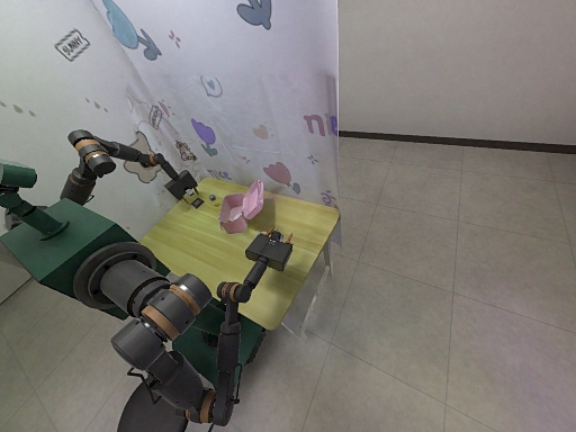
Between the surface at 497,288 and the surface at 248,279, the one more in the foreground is the surface at 248,279.
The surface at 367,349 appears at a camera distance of 1.23 m.
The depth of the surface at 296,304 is 1.48 m.
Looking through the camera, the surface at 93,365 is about 1.52 m away.
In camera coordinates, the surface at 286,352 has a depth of 1.31 m.
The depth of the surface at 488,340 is 1.14 m.
